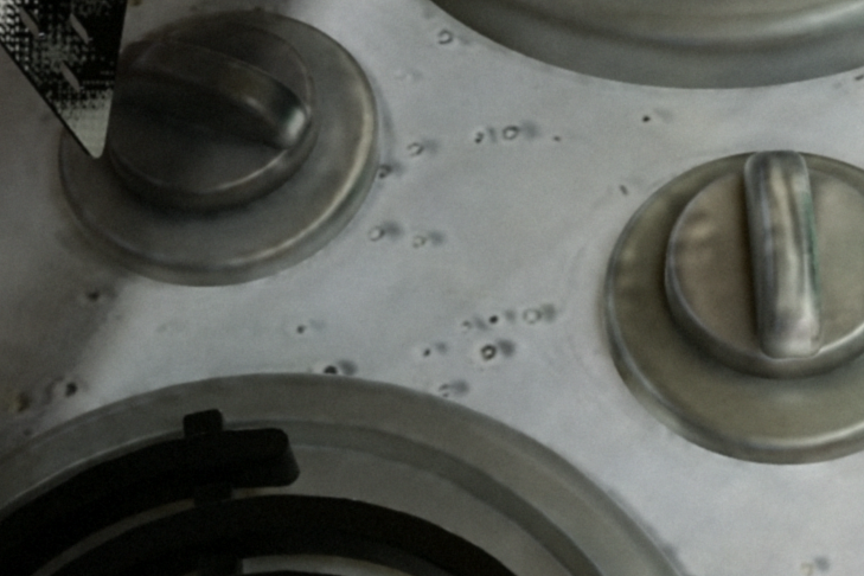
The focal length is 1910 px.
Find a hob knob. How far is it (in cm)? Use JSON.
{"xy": [241, 108], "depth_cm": 29.4}
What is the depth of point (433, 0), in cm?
32.7
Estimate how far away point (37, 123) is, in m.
0.320
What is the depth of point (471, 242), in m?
0.299
